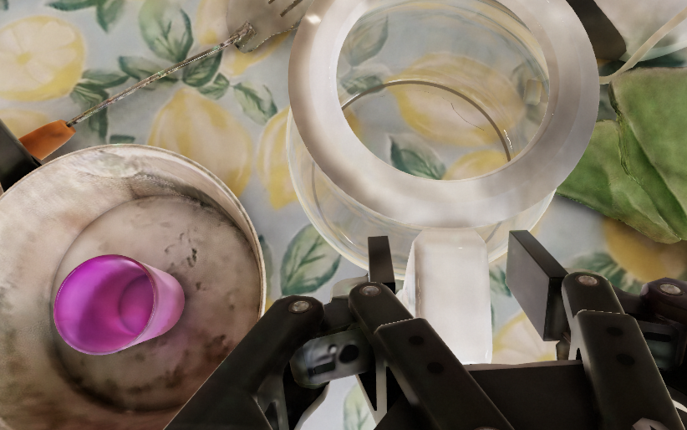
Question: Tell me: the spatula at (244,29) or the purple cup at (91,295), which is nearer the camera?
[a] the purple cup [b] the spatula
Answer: [a]

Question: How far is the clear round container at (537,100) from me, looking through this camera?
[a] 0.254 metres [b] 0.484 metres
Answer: [a]

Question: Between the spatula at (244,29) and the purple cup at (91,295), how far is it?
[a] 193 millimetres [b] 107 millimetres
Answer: [a]

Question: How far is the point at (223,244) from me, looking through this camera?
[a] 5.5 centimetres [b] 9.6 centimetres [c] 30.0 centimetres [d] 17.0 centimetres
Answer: [c]

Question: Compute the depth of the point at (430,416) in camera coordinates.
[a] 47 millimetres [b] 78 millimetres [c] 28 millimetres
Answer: [b]

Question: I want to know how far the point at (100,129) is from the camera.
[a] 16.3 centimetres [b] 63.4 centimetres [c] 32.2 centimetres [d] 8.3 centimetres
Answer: [c]

